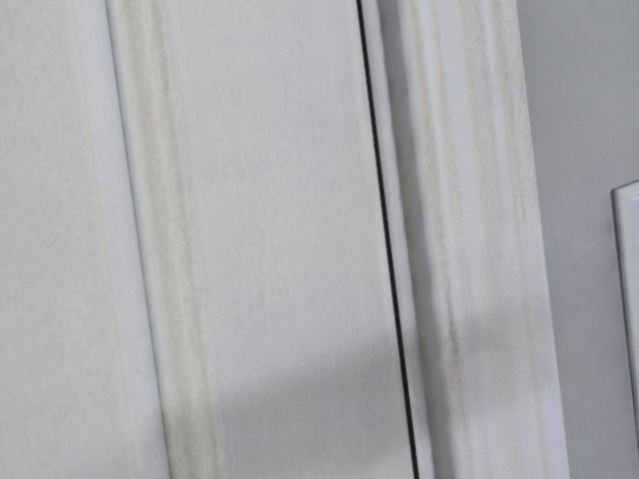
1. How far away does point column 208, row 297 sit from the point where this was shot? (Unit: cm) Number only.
106.6
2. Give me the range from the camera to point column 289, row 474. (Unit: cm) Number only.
110.2
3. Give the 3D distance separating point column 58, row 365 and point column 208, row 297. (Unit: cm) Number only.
7.9
